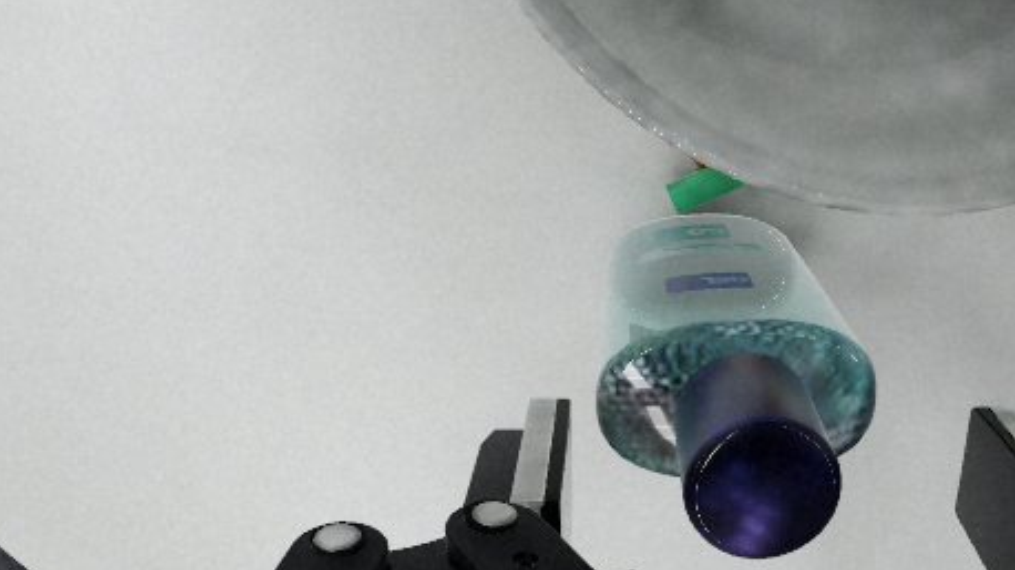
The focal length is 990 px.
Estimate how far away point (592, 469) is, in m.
0.267
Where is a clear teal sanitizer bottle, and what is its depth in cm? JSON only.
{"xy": [677, 271], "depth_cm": 19.2}
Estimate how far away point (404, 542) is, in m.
0.279
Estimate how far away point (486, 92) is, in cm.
22.6
